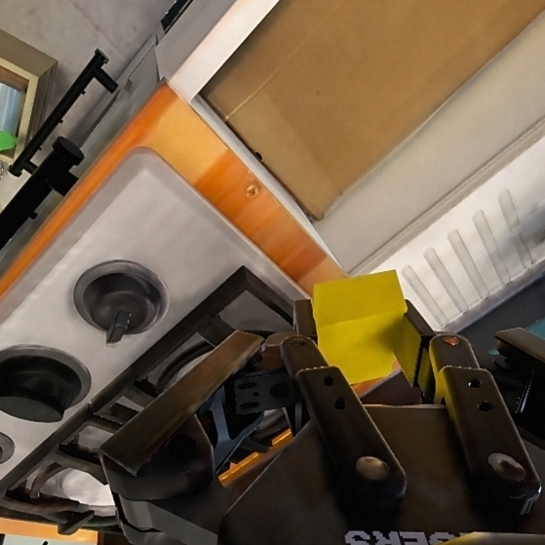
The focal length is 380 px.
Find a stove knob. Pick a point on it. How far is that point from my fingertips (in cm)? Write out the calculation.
Where the fingertips would meet: pixel (349, 317), depth ≈ 17.0 cm
Stove knob: pixel (37, 395), depth ≈ 21.0 cm
Ahead = object depth − fingertip depth = 21.0 − 17.0 = 4.0 cm
Right of the fingertips ≈ -16.6 cm
Down from the fingertips ≈ 4.3 cm
Total distance = √(ahead² + right² + down²) = √(4.0² + (-16.6)² + 4.3²) = 17.6 cm
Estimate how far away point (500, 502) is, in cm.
6.8
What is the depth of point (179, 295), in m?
0.213
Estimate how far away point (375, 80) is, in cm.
26.1
